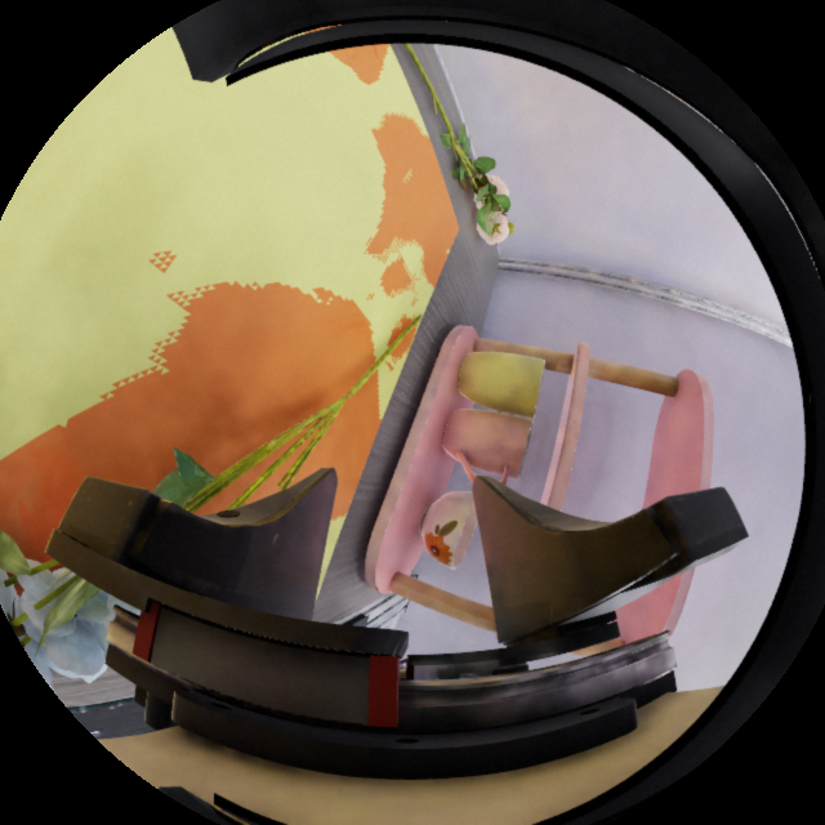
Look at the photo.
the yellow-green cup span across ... 3.0 inches
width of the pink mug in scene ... 3.0 inches
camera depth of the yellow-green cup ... 14.5 inches
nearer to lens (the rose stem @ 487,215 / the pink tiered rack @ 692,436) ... the pink tiered rack
